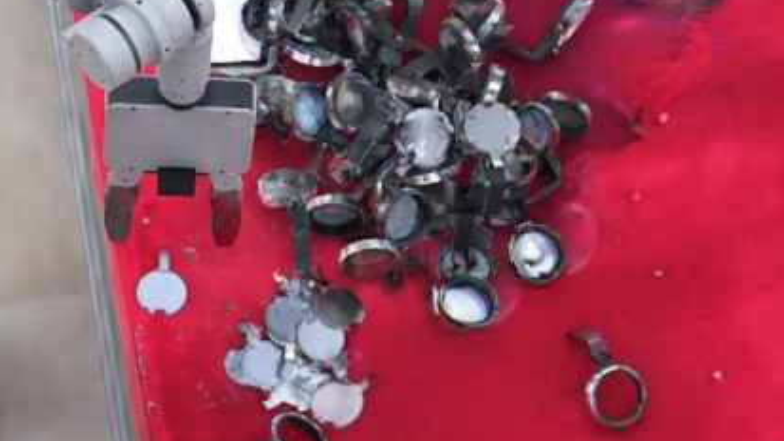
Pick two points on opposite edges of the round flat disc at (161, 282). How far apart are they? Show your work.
Actual size ≈ 5.5 cm
Opposite edges: (137, 295), (179, 274)
Size in the image = √((179 − 137)² + (295 − 274)²) = 47 px
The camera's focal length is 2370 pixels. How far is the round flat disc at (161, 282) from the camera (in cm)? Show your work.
Depth = focal length × actual size / size in the image = 2370 × 5.5 / 47 = 277.3 cm
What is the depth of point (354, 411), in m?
2.619
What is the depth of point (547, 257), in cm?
271.8
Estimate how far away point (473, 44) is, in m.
2.718
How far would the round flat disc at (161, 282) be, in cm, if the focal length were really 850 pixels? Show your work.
Depth = focal length × actual size / size in the image = 850 × 5.5 / 47 = 99.5 cm
